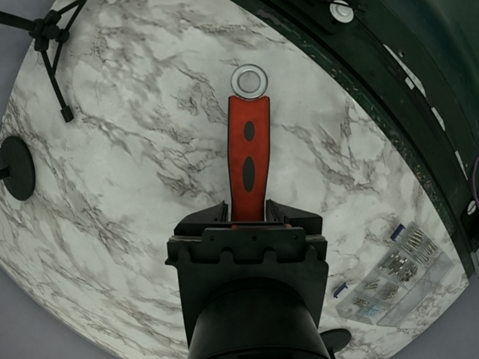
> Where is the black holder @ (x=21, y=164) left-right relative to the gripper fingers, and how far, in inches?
Looks like 13.2in left.
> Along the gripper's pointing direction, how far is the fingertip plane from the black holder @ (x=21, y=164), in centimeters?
The black holder @ (x=21, y=164) is 2.7cm ahead.
